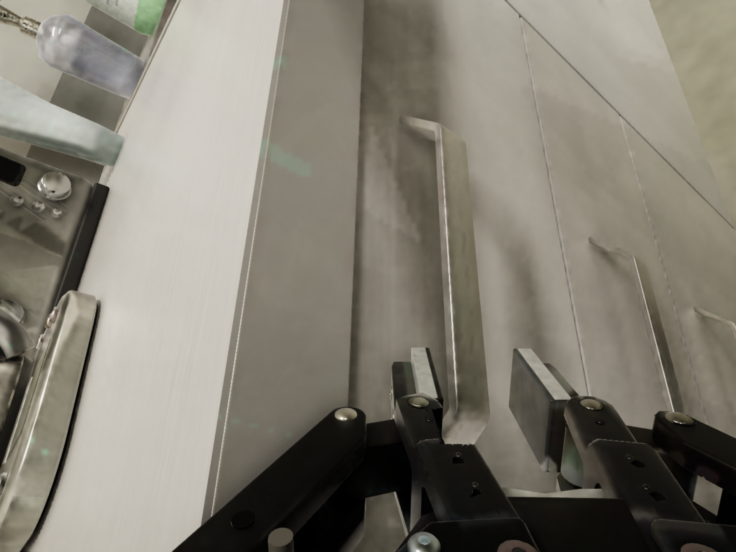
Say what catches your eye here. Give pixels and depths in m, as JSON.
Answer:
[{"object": "pale tapered container", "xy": [105, 148], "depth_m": 0.580}, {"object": "soap dispenser", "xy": [106, 58], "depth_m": 0.678}]

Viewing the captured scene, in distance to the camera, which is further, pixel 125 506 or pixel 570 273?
pixel 570 273

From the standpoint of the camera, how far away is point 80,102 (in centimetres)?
78.2

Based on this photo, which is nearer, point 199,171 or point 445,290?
point 445,290

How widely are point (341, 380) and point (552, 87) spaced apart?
0.386 m

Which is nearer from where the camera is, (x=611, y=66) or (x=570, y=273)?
(x=570, y=273)

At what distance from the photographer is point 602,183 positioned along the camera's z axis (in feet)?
1.379

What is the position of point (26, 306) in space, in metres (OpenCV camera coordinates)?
(-0.320, 0.029, 0.446)

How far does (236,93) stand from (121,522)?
0.529 feet

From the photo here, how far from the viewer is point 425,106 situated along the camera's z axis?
0.893 feet

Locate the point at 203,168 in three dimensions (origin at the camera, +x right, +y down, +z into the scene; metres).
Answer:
(-0.070, -0.046, 0.203)

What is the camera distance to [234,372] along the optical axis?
12.0 centimetres

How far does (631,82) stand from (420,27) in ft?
1.517

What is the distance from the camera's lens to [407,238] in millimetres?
221

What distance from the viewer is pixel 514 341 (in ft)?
0.818

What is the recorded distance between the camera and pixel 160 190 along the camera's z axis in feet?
0.902

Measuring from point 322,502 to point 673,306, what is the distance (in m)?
0.443

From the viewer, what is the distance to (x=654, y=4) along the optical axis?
1124 mm
